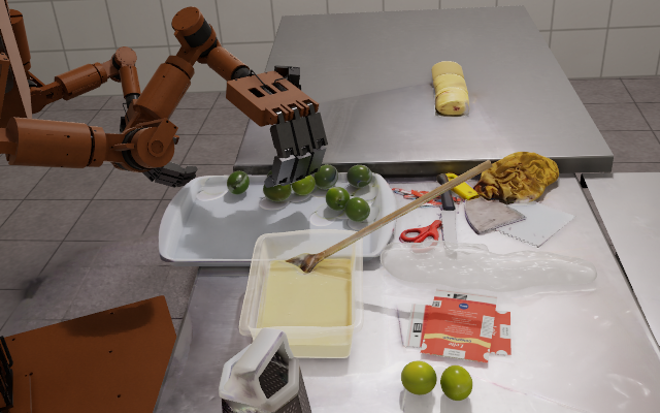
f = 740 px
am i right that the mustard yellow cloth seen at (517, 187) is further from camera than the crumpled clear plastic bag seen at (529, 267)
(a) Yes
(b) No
(a) Yes
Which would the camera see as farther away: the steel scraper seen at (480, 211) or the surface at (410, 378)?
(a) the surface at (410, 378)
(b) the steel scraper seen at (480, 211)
(b) the steel scraper seen at (480, 211)
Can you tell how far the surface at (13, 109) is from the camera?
5 feet
